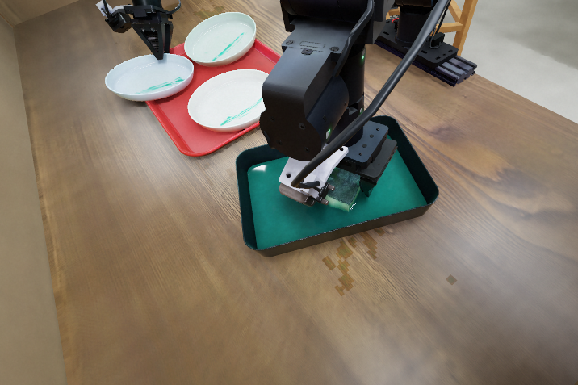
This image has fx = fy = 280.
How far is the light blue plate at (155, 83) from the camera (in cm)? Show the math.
Physical size ≈ 18.9 cm
Edge pixels: (105, 77), (192, 77)
Apparent size = 192 − 105 = 87 px
Distance from the camera = focal length × physical size ÷ apparent size = 280 × 18.9 ÷ 87 = 60.8 cm
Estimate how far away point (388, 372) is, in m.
0.309
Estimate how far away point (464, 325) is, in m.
0.326
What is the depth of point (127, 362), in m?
0.342
